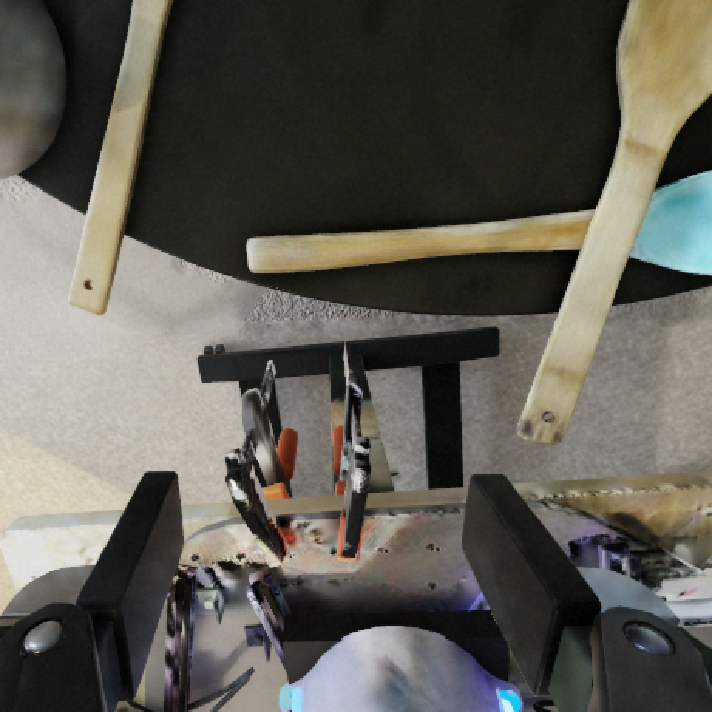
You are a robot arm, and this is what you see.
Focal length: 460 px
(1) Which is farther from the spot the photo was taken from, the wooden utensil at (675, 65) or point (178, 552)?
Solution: wooden utensil at (675, 65)
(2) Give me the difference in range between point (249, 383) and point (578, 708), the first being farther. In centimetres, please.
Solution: 94.6
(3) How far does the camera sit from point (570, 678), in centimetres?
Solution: 7.5
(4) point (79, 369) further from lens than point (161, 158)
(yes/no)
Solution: Yes
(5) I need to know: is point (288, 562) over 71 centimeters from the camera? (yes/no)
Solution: No
